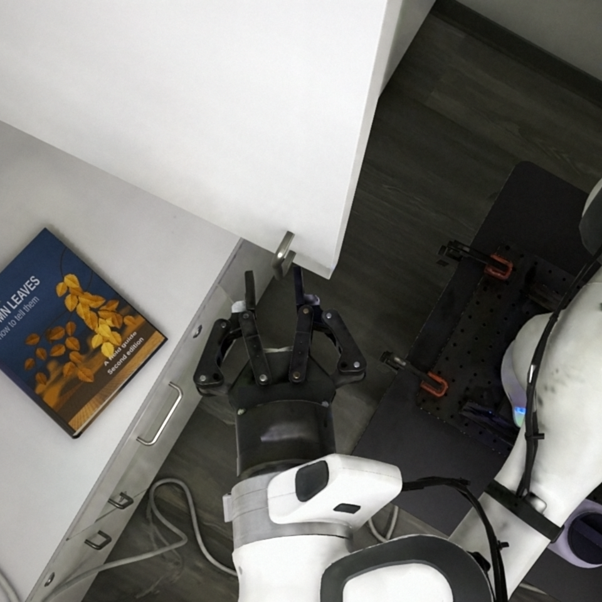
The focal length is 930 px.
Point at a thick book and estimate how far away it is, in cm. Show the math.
Location: (41, 326)
Opposite edges: (12, 382), (107, 283)
Size in the image = sqrt((107 - 12)^2 + (382 - 283)^2) = 137 px
True size: about 19.4 cm
Depth = focal length * true size / size in the image = 930 * 19.4 / 137 = 131.7 cm
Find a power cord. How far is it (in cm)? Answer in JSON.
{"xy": [223, 568], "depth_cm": 216.5}
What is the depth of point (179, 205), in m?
0.890
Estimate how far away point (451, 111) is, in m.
2.283
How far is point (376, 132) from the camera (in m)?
2.280
